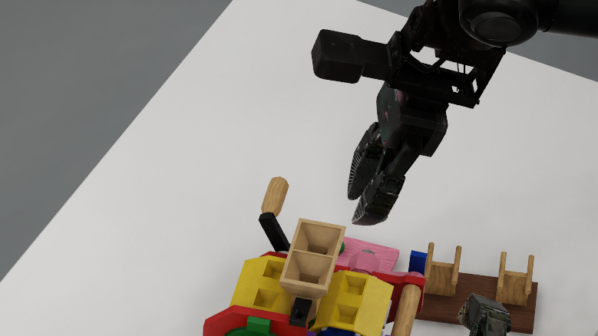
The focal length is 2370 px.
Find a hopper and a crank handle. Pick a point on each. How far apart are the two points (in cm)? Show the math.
Hopper: pixel (315, 268), depth: about 226.0 cm
Crank handle: pixel (271, 199), depth: about 235.3 cm
Difference across the image: about 7.9 cm
Depth difference = 235.3 - 226.0 = 9.3 cm
Distance = sqrt(difference across the image^2 + depth difference^2) = sqrt(7.9^2 + 9.3^2) = 12.2 cm
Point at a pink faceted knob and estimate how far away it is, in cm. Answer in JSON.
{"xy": [366, 266], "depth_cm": 234.7}
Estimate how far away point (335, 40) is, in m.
2.38
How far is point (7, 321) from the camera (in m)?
2.53
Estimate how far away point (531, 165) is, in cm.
270.8
